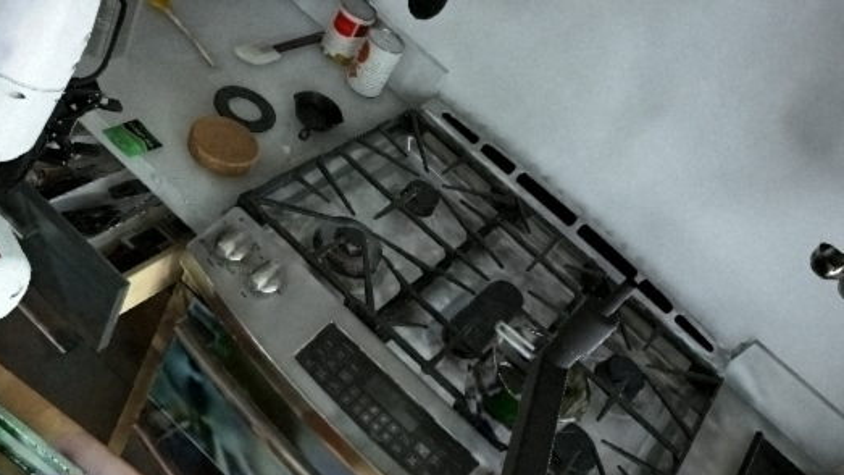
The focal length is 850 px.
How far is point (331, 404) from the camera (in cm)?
119.3
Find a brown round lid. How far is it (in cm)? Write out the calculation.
Location: (228, 152)
Edge pixels: (190, 130), (254, 162)
Apparent span = √((254 − 190)² + (162 − 130)²) = 72 px
Physical span ≈ 11.4 cm
Depth = focal length × physical span ÷ apparent span = 850 × 11.4 ÷ 72 = 134.6 cm
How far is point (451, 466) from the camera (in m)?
1.191
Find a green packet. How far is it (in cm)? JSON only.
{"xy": [131, 136], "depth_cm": 133.6}
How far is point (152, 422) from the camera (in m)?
1.568
